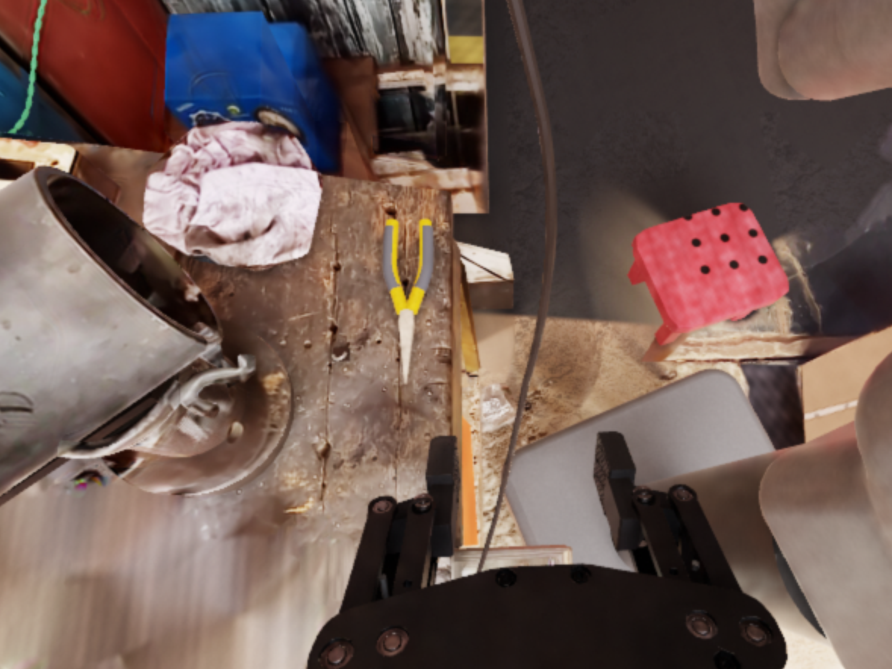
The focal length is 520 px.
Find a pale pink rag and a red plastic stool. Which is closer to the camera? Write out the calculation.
Pale pink rag: at (200, 188), depth: about 49.8 cm
Red plastic stool: at (683, 271), depth: about 117.8 cm
Depths: 49.8 < 117.8
Closer: pale pink rag
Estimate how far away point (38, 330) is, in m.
0.231
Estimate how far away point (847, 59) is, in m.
0.292
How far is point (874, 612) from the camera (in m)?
0.301
